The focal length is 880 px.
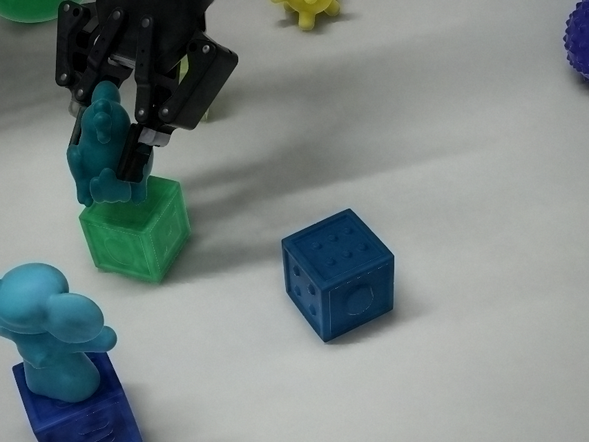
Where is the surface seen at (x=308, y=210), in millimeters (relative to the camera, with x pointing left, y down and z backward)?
(-11, -8, -678)

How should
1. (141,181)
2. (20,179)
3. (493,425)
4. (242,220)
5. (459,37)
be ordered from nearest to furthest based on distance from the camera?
1. (493,425)
2. (141,181)
3. (242,220)
4. (20,179)
5. (459,37)

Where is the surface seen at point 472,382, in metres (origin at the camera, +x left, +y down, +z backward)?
(-0.112, 0.102, -0.556)

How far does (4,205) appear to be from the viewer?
709mm

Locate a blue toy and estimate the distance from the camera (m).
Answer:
(23,297), 0.454 m

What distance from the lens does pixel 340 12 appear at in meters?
0.876

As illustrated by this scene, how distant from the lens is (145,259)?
2.035 feet

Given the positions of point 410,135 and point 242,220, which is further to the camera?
point 410,135

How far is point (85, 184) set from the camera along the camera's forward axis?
579 millimetres

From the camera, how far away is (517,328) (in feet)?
1.914

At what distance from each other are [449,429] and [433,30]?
1.432 ft

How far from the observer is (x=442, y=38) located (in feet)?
2.724

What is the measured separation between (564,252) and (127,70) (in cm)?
33.2

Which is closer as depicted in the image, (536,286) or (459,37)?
(536,286)

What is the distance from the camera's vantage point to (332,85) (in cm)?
79.1

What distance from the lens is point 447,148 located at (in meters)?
0.718

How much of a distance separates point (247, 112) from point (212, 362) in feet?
0.879

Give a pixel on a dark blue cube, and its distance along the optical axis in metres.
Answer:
[327, 283], 0.552 metres

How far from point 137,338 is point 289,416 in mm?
124

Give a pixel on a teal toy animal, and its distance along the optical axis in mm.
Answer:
(85, 168), 575 mm
